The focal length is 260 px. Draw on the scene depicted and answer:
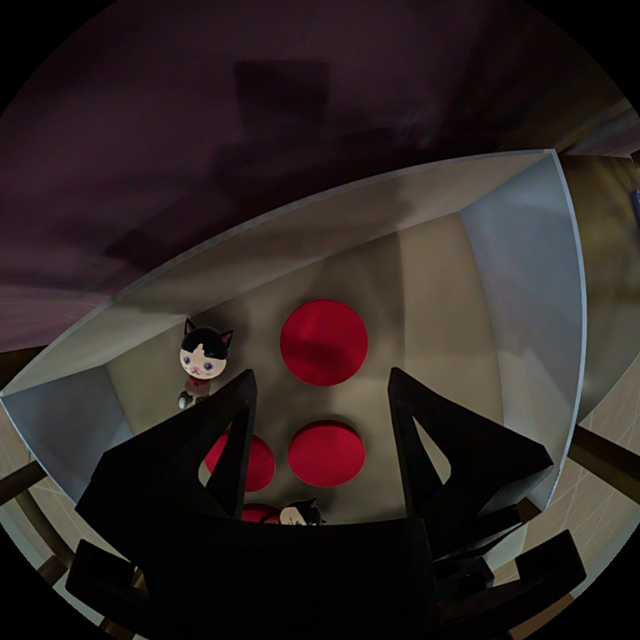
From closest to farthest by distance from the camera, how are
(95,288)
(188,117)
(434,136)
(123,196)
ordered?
(188,117)
(123,196)
(434,136)
(95,288)

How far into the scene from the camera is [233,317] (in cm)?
13.6

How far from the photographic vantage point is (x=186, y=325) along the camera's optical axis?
0.122 meters

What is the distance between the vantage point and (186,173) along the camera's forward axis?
0.132 meters

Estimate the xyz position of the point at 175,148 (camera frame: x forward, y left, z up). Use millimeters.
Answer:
(105, 79, 93)

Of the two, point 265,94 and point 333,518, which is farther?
point 333,518

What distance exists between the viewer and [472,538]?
40 mm

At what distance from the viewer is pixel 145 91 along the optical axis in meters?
0.059

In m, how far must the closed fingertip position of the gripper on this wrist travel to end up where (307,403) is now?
0.033

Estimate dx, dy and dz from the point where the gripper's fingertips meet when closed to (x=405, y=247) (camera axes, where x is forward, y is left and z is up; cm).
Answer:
(2.0, -4.6, 6.6)

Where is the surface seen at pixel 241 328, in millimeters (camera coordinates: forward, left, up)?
(137, 43, -5)

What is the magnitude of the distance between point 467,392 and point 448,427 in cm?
10.1

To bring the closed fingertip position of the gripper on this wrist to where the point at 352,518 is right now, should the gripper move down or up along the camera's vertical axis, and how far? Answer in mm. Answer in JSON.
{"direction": "down", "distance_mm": 113}

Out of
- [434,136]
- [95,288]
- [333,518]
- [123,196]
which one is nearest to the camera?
[123,196]

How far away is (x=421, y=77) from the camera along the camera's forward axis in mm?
95

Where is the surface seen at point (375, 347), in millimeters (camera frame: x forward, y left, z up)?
(138, -30, -15)

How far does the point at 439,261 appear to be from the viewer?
0.442 ft

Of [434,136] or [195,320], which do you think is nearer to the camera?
[195,320]

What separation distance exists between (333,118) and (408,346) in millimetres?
146

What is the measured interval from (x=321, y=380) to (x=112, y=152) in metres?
0.161

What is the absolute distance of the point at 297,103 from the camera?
0.351 ft

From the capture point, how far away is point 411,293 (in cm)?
13.6

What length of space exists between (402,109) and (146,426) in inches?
10.79

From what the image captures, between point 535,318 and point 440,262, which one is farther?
point 440,262

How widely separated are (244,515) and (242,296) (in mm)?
146

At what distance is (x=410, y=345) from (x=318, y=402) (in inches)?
2.36

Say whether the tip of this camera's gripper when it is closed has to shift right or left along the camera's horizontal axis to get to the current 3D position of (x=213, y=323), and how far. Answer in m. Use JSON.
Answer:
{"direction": "left", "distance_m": 0.060}
